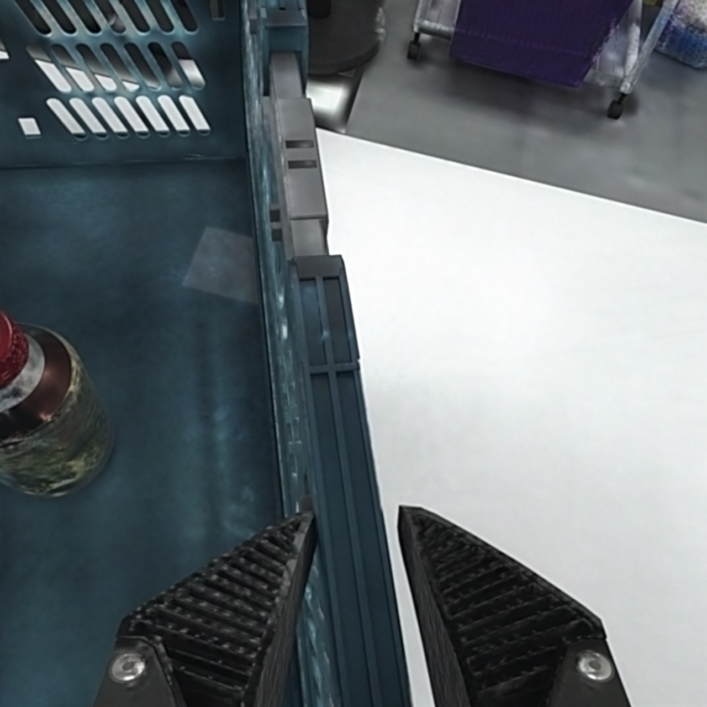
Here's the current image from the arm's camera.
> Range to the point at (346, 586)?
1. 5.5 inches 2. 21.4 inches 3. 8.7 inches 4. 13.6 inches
1
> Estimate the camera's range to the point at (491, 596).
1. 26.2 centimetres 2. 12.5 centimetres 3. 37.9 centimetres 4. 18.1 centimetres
2
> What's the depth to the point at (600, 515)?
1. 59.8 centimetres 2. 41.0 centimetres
2
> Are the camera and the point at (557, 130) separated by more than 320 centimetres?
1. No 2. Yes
1
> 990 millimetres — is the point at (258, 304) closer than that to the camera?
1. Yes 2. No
1
